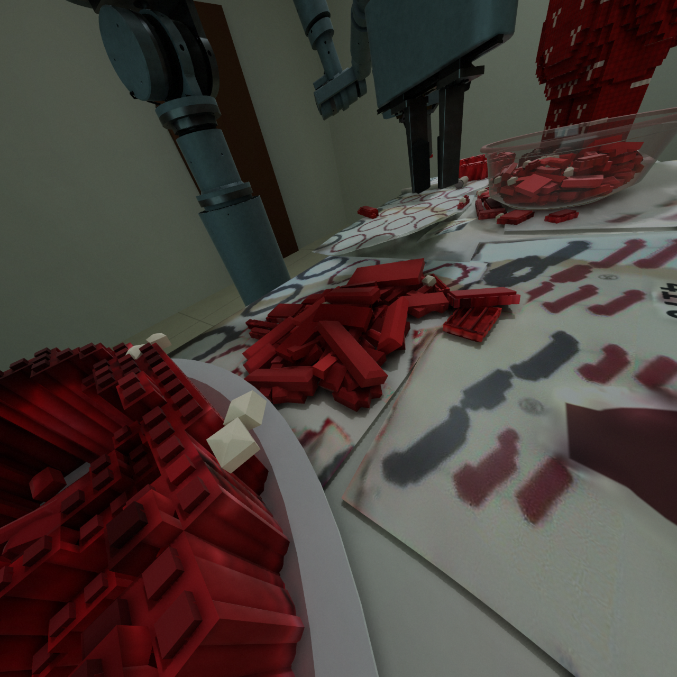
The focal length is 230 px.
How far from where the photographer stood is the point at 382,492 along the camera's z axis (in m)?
0.095

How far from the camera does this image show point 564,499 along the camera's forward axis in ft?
0.269

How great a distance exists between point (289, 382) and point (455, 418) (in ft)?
0.291

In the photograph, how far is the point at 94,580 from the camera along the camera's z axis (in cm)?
6.9

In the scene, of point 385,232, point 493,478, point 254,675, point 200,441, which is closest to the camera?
point 254,675

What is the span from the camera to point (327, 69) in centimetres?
63.2

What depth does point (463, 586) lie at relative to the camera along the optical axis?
2.89 inches

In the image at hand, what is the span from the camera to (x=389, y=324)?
0.156 meters

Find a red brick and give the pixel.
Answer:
[493,300]

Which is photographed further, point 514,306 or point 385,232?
point 385,232

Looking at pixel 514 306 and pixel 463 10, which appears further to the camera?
pixel 463 10

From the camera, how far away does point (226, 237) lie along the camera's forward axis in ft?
1.909

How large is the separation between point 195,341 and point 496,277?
278mm

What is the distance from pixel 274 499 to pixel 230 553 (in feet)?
0.106

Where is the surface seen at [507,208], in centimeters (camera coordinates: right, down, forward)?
(24.7, -19.0, 34.3)

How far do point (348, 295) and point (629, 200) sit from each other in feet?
1.162

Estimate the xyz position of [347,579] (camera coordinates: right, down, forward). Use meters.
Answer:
(0.002, 0.063, 0.062)

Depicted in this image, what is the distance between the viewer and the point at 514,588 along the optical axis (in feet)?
0.227
